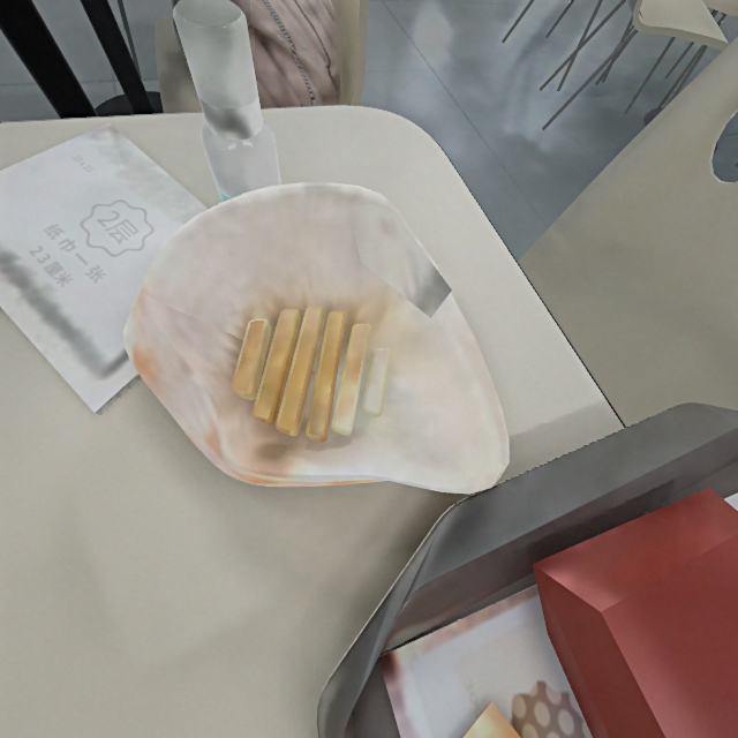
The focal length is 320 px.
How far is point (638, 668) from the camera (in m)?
0.104
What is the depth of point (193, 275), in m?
0.136
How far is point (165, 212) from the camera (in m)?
0.206
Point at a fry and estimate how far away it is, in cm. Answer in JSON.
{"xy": [371, 391], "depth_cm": 13.4}
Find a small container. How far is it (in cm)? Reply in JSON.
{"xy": [248, 136], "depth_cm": 15.1}
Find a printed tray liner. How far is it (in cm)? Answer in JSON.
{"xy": [502, 653], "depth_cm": 13.3}
